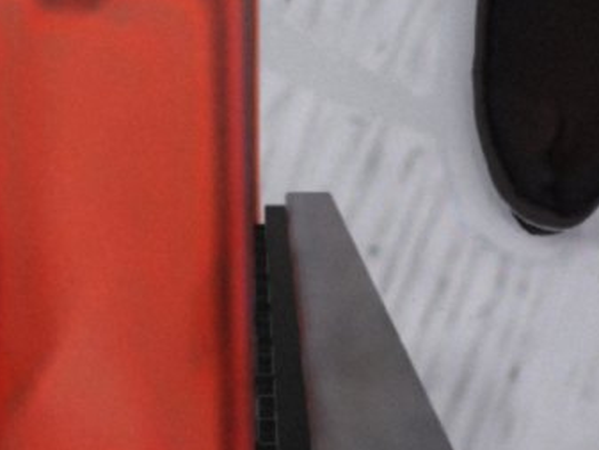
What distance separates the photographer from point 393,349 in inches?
4.17

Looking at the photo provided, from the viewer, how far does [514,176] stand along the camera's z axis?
0.244 m

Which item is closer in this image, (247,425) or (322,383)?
(322,383)

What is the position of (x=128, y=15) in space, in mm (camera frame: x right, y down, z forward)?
(-16, -20, 147)

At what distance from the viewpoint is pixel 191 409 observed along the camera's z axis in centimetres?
14.9

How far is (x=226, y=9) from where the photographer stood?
0.484 ft

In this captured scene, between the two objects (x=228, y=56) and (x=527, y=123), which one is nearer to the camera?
(x=228, y=56)

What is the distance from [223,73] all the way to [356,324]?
0.044 metres

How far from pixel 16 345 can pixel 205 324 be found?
18 millimetres

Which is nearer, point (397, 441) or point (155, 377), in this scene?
point (397, 441)

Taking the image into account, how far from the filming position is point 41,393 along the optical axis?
0.148 meters

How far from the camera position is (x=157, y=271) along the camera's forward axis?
14.8 centimetres

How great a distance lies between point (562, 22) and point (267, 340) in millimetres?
150

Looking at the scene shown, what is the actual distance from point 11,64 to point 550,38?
125 millimetres

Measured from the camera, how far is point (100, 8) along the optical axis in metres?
0.147

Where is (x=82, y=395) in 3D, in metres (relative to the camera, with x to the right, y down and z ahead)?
(-0.021, 0.016, 0.149)

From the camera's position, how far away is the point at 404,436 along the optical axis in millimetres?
92
